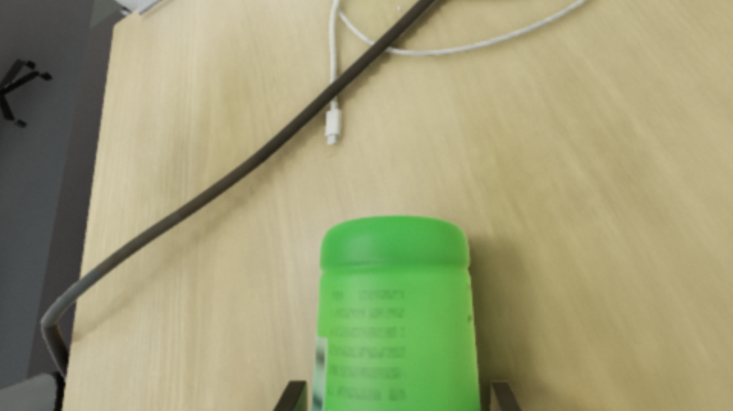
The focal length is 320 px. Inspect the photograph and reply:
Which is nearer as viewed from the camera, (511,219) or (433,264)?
(433,264)

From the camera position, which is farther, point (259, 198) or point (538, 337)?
point (259, 198)

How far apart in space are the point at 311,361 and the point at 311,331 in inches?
0.62

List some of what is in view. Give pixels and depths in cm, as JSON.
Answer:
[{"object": "black cable", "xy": [139, 241], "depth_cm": 24.1}, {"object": "green tea bottle", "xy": [381, 396], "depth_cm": 10.5}]

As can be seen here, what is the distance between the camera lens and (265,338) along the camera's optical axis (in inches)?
8.29

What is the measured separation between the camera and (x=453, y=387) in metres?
0.11

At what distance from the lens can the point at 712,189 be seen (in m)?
0.12

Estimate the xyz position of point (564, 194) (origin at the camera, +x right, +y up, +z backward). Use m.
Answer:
(0.100, 0.006, -0.150)

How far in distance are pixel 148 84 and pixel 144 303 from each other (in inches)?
8.87

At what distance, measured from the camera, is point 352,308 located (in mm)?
116

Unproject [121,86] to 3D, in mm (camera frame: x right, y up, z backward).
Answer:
(-263, 133, -381)

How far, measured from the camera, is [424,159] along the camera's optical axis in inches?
7.51

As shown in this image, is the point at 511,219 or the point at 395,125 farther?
the point at 395,125

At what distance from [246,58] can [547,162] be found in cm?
26.8

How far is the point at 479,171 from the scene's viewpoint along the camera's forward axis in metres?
0.17

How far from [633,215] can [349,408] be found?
5.66 inches

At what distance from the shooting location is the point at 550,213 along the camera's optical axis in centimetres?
15.1

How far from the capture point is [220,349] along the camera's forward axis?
0.22 meters
